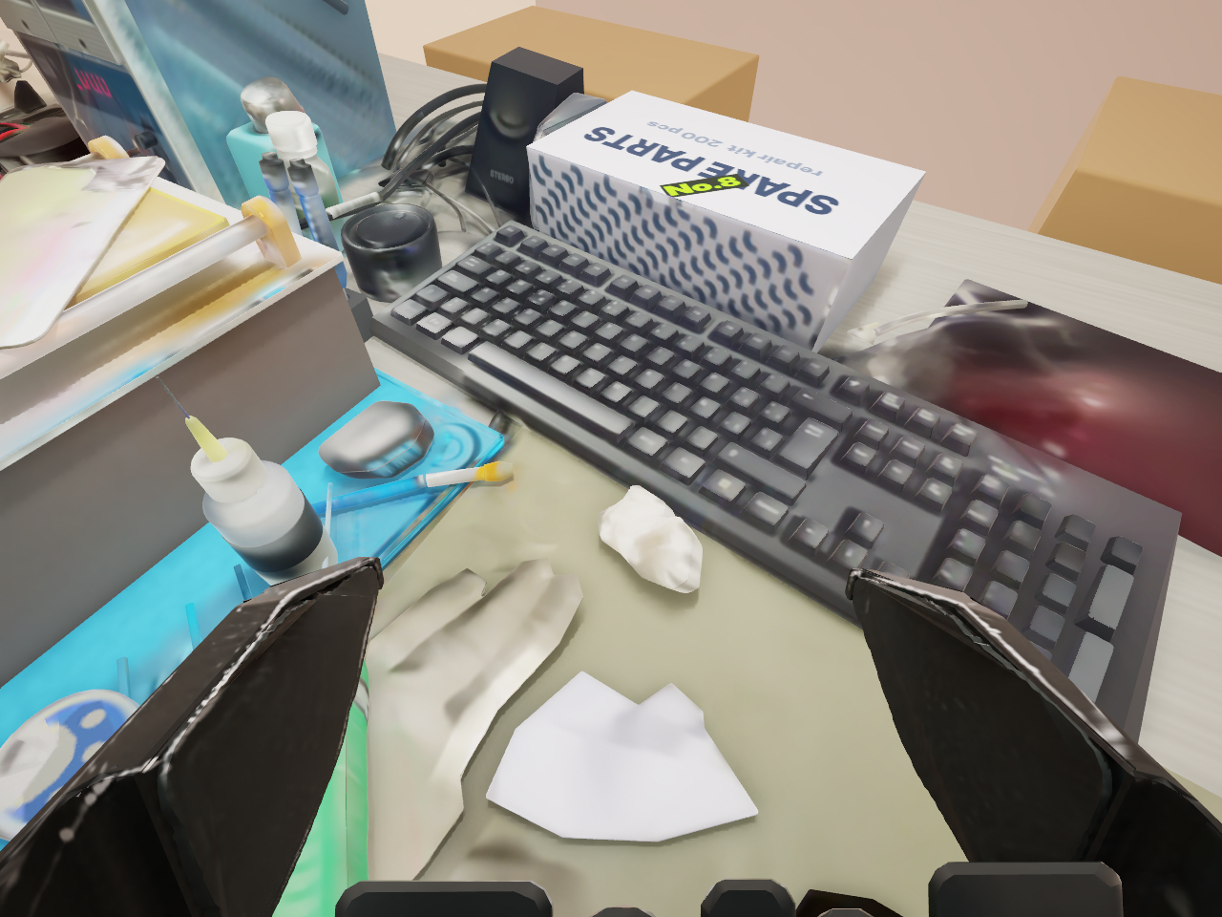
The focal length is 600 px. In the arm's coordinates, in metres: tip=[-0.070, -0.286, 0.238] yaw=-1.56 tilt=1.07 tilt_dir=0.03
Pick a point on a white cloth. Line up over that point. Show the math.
White cloth: at (677, 777)
Where the gripper would land: (612, 782)
Offset right in the picture ≈ 0.025 m
Offset up in the picture ≈ 0.002 m
Picture right, in the arm's axes = (cos(yaw), sin(yaw)) = (cos(-1.56), sin(-1.56)) = (0.011, -1.000)
Picture up, in the arm's axes = (-sin(yaw), cos(yaw)) = (1.000, 0.011)
Move = offset right × picture right + offset up × picture up = 0.025 × (0.011, -1.000) + 0.002 × (1.000, 0.011) = (0.002, -0.025) m
New position = tip + move = (-0.070, -0.286) + (0.002, -0.025) = (-0.068, -0.311) m
Length of the move = √(0.002² + (-0.025)²) = 0.025 m
Lined up before the move (within 0.02 m)? 0.025 ≥ 0.02, so no
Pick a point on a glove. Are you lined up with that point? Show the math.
Glove: at (413, 716)
Where the gripper would land: (612, 782)
Offset right in the picture ≈ -0.081 m
Offset up in the picture ≈ 0.024 m
Picture right, in the arm's axes = (cos(yaw), sin(yaw)) = (cos(-1.56), sin(-1.56)) = (0.011, -1.000)
Picture up, in the arm's axes = (-sin(yaw), cos(yaw)) = (1.000, 0.011)
Move = offset right × picture right + offset up × picture up = -0.081 × (0.011, -1.000) + 0.024 × (1.000, 0.011) = (0.023, 0.081) m
New position = tip + move = (-0.070, -0.286) + (0.023, 0.081) = (-0.047, -0.205) m
Length of the move = √(0.023² + 0.081²) = 0.084 m
Lined up (within 0.02 m)? 0.084 ≥ 0.02, so no
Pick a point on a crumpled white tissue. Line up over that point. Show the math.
Crumpled white tissue: at (659, 543)
Where the gripper would land: (612, 782)
Offset right in the picture ≈ 0.022 m
Offset up in the picture ≈ 0.095 m
Picture right, in the arm's axes = (cos(yaw), sin(yaw)) = (cos(-1.56), sin(-1.56)) = (0.011, -1.000)
Picture up, in the arm's axes = (-sin(yaw), cos(yaw)) = (1.000, 0.011)
Move = offset right × picture right + offset up × picture up = 0.022 × (0.011, -1.000) + 0.095 × (1.000, 0.011) = (0.095, -0.021) m
New position = tip + move = (-0.070, -0.286) + (0.095, -0.021) = (0.025, -0.307) m
Length of the move = √(0.095² + (-0.021)²) = 0.097 m
Lined up before the move (within 0.02 m)? 0.097 ≥ 0.02, so no
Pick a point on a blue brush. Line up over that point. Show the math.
Blue brush: at (410, 482)
Where the gripper would land: (612, 782)
Offset right in the picture ≈ -0.106 m
Offset up in the picture ≈ 0.141 m
Picture right, in the arm's axes = (cos(yaw), sin(yaw)) = (cos(-1.56), sin(-1.56)) = (0.011, -1.000)
Picture up, in the arm's axes = (-sin(yaw), cos(yaw)) = (1.000, 0.011)
Move = offset right × picture right + offset up × picture up = -0.106 × (0.011, -1.000) + 0.141 × (1.000, 0.011) = (0.140, 0.108) m
New position = tip + move = (-0.070, -0.286) + (0.140, 0.108) = (0.070, -0.178) m
Length of the move = √(0.140² + 0.108²) = 0.177 m
Lined up before the move (within 0.02 m)? 0.177 ≥ 0.02, so no
